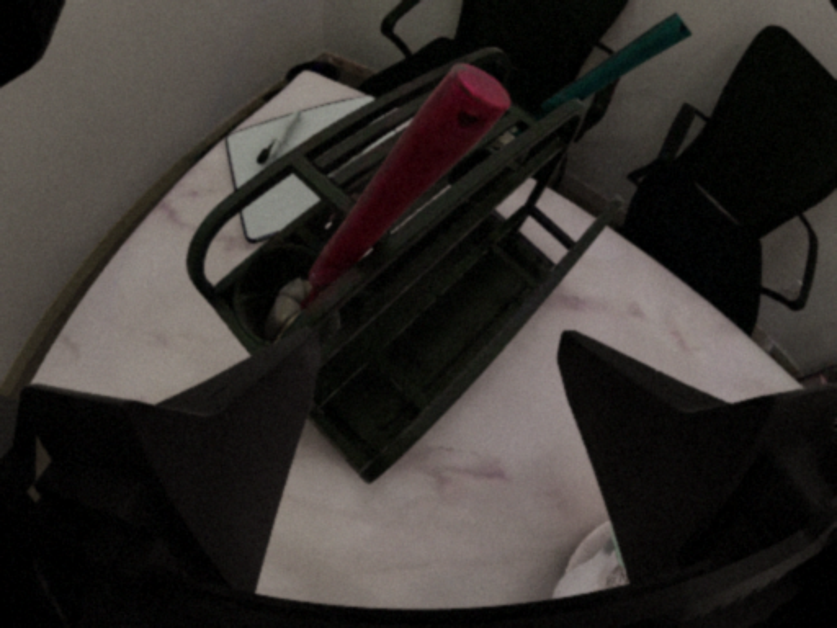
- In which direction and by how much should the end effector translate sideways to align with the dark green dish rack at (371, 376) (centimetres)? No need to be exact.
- Left by 6 cm.
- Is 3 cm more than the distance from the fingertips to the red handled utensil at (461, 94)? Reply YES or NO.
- NO.
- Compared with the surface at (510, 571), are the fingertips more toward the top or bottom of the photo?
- Top.
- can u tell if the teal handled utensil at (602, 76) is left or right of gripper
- Right.
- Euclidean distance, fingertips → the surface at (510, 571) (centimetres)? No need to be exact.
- 39 cm.
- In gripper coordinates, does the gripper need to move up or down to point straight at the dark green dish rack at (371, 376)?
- Down.
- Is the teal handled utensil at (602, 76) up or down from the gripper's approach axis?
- Up.
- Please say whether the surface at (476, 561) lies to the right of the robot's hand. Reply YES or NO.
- YES.
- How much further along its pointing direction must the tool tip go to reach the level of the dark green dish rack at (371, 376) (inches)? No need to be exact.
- 10 in.
